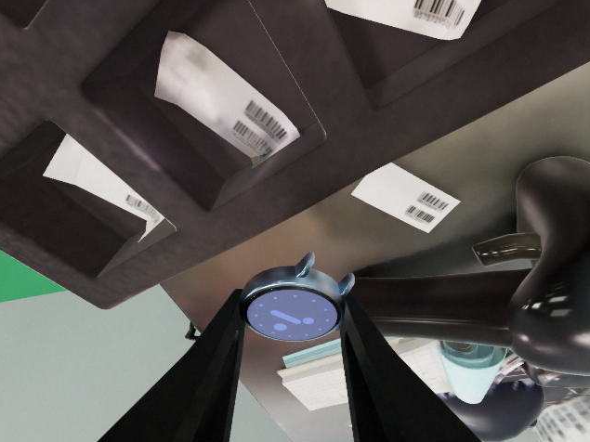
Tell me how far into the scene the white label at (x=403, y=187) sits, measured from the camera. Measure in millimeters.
146 millimeters.

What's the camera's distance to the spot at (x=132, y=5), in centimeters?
6.9 centimeters.

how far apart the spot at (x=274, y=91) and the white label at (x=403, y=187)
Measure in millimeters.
89 millimeters.

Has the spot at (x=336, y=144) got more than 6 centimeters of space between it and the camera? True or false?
True.

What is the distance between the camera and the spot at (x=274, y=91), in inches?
4.2 inches.

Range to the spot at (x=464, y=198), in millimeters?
154 millimeters.

